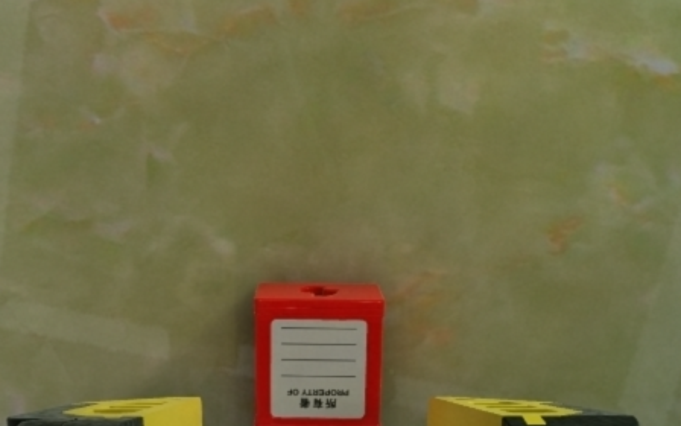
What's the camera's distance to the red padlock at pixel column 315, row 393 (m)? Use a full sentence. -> Relative to the camera, the red padlock at pixel column 315, row 393 sits at a depth of 0.20 m.
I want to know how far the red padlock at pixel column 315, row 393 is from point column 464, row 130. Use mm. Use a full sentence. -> The red padlock at pixel column 315, row 393 and point column 464, row 130 are 91 mm apart.
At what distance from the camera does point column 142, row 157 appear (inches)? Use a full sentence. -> In camera coordinates, point column 142, row 157 has a depth of 8 in.
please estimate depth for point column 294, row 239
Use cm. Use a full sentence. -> The depth of point column 294, row 239 is 21 cm.
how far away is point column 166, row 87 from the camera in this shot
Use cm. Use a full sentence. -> Measured from the camera, point column 166, row 87 is 20 cm away.
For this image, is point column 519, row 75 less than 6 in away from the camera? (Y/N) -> N
